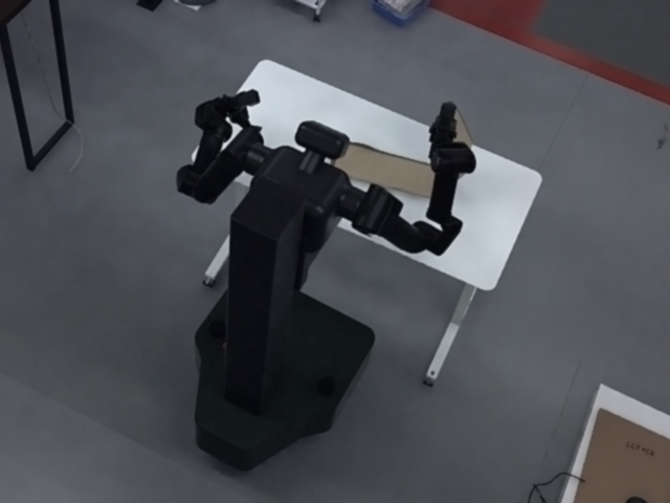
### Measure the white box @ (661, 425) to the spot at pixel (501, 411), straight line. Round it. Don't use digits.
Two feet.

### Tell me the distance between the camera and the white box @ (661, 425). Round it. Don't use digits.
Thirteen feet.

### Quick one: depth of the spot at pixel (144, 265)? Round it. Don't use digits.
Fourteen feet.

### Compute the depth of the spot at pixel (248, 82) in camera coordinates. Round it. Don't use digits.
Thirteen feet.

### Between the spot at pixel (144, 265) and the spot at pixel (649, 157), how far is it? Round it. Don't use digits.
Eight feet.

### how much deeper in the frame is the spot at pixel (667, 371) than the spot at pixel (203, 149)
Round it. Don't use digits.
Three feet.

